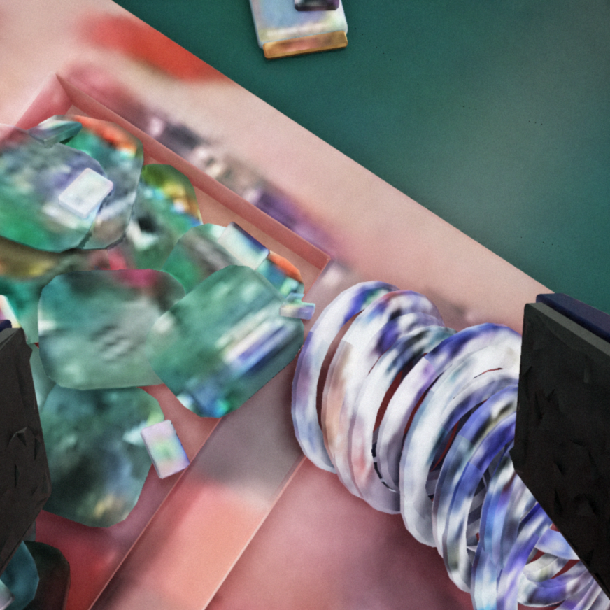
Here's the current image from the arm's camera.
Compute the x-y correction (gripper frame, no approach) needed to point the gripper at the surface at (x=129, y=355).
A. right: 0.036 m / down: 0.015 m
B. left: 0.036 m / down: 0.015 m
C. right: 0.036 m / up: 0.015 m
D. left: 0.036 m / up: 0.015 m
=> B.
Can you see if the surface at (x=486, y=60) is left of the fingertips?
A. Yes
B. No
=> B.
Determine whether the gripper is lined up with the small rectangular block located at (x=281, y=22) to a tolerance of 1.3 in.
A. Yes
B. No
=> B.
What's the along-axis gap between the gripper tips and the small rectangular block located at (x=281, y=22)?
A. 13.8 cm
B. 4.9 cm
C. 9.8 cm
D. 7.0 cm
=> A.
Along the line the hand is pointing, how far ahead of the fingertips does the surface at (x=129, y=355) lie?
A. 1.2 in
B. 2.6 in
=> B.
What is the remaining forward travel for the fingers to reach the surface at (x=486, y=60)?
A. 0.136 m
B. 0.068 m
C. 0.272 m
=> A.
